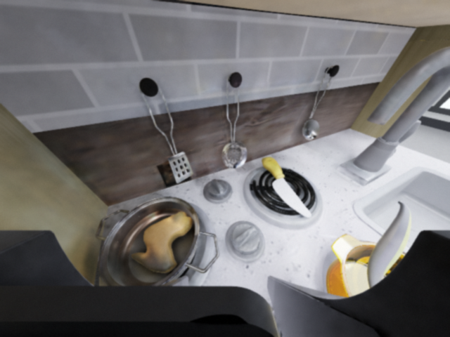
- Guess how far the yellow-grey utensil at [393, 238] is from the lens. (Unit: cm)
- 11.5 cm
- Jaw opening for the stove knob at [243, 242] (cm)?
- 3.6 cm
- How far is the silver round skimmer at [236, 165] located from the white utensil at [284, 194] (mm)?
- 100 mm
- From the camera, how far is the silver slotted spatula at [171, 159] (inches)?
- 8.1 in
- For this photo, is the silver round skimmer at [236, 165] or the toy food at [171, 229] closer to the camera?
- the toy food
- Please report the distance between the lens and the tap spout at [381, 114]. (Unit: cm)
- 17.9 cm
